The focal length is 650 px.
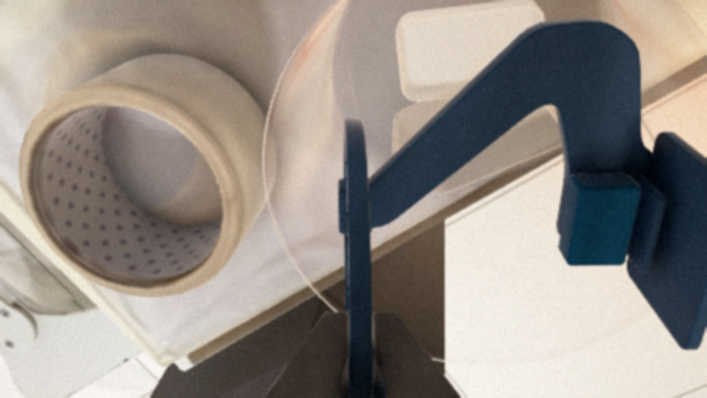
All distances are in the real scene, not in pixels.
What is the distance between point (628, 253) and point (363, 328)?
0.272 feet

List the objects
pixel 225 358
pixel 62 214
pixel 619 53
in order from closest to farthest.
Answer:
pixel 619 53
pixel 62 214
pixel 225 358

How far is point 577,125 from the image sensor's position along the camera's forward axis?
141mm

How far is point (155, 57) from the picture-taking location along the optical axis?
0.885 ft

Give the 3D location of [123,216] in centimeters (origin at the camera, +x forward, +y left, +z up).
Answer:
(29.9, 10.6, -0.8)

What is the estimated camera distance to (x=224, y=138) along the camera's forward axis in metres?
0.242

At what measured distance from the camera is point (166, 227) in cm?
30.8

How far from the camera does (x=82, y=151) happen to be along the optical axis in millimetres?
282

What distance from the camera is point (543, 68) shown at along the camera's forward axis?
0.135 meters

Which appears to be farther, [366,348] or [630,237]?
[630,237]

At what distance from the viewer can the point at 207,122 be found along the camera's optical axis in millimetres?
239

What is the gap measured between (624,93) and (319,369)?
9.1 cm

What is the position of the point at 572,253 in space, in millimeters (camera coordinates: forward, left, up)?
(147, -50, -12)

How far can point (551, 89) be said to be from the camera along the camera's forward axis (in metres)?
0.137

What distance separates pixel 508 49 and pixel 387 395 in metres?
0.080

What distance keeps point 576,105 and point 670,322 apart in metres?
0.052

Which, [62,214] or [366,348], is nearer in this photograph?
[366,348]
